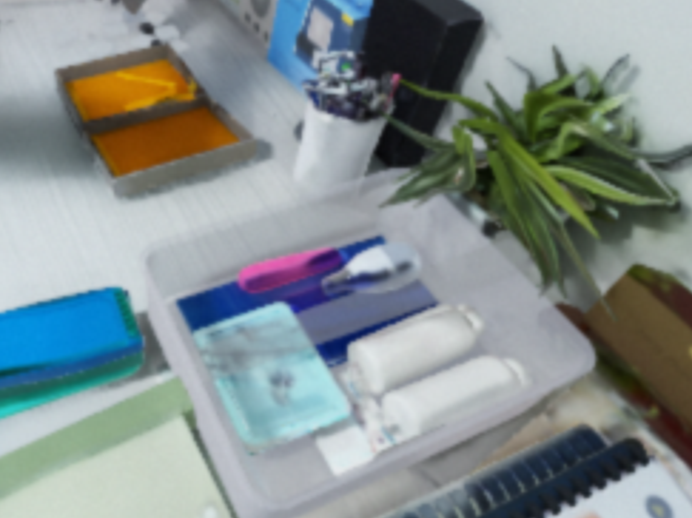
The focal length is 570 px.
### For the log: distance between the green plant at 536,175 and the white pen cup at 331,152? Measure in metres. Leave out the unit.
0.196

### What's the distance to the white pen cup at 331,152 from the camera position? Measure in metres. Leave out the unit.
0.618

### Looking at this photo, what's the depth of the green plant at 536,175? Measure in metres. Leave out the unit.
0.511

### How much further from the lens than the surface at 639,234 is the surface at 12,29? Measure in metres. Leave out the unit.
0.156

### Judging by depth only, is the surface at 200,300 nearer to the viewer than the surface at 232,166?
yes

